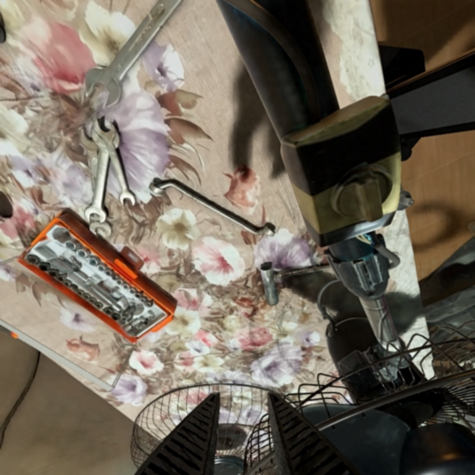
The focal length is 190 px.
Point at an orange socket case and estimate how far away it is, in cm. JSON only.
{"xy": [40, 325], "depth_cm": 27.3}
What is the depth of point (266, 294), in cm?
35.9
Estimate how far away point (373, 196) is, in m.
0.084
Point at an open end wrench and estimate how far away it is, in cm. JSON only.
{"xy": [101, 176], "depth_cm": 27.8}
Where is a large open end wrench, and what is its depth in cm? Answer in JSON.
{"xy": [132, 51], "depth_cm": 23.0}
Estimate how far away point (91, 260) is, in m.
0.312
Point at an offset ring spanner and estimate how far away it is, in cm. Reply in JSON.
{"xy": [157, 187], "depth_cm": 27.6}
